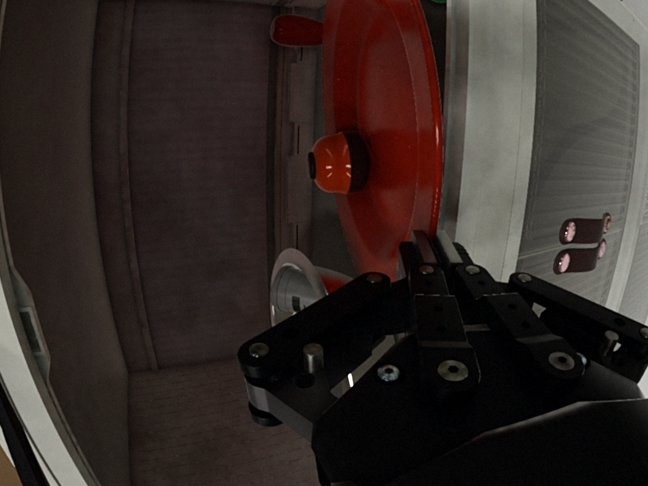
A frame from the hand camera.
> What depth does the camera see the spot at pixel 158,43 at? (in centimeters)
The camera is 33.5 cm from the spot at pixel 158,43.
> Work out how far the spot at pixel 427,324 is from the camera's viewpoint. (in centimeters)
Depth: 9.0 cm.
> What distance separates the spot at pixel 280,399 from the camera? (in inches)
Around 3.3 in.
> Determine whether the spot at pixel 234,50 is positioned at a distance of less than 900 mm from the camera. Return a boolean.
true
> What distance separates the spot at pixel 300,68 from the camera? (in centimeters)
Close to 39.7 cm.
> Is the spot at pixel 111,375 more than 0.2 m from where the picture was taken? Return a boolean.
true
